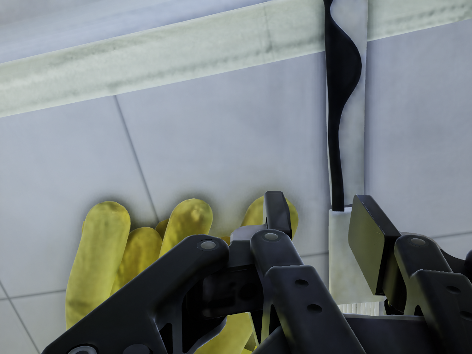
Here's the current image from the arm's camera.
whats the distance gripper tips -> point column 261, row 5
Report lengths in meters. 0.099
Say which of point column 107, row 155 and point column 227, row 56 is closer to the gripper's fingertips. point column 227, row 56
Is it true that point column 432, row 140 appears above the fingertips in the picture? yes
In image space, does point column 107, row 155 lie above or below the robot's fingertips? above
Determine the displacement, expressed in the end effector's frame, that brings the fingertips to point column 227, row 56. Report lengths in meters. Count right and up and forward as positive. -0.036, 0.058, 0.044
